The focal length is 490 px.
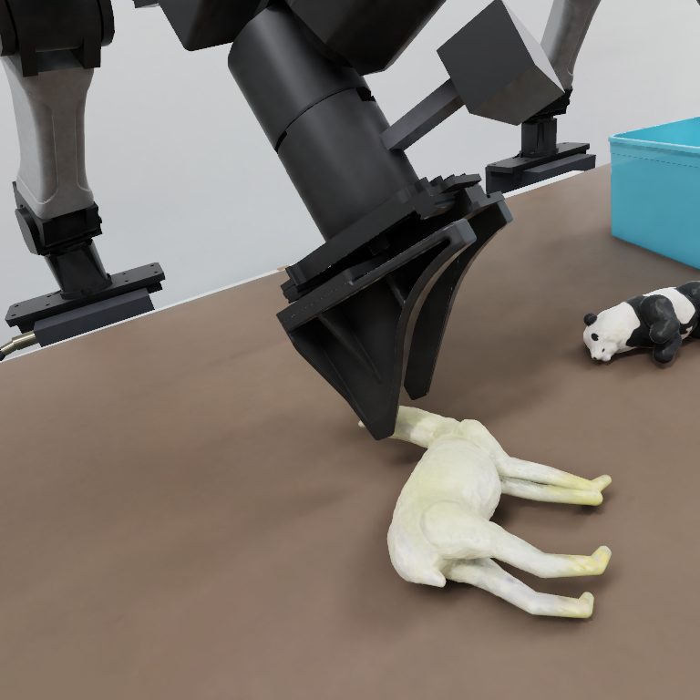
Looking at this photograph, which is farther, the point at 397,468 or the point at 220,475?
the point at 220,475

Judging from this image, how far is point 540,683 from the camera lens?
181 mm

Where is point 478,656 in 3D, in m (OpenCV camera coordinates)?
(0.050, 0.120, 0.192)

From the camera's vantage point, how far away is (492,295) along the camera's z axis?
46.7 centimetres

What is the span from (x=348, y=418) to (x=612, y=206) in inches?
15.48

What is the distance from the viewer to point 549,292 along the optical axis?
453 millimetres

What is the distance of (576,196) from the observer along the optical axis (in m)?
0.697

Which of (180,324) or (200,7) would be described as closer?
(200,7)

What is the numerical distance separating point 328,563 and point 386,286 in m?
0.137

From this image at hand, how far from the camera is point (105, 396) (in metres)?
0.424

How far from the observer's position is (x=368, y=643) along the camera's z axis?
8.04 inches

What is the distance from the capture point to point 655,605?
0.198 m

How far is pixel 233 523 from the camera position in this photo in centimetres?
27.4

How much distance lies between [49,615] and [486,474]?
0.222 m

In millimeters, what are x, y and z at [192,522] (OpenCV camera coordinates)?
(-89, 98, 280)

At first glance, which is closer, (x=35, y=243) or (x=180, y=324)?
(x=180, y=324)

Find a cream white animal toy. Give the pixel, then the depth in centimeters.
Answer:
[462, 540], 19.5 centimeters

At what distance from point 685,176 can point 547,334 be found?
191 millimetres
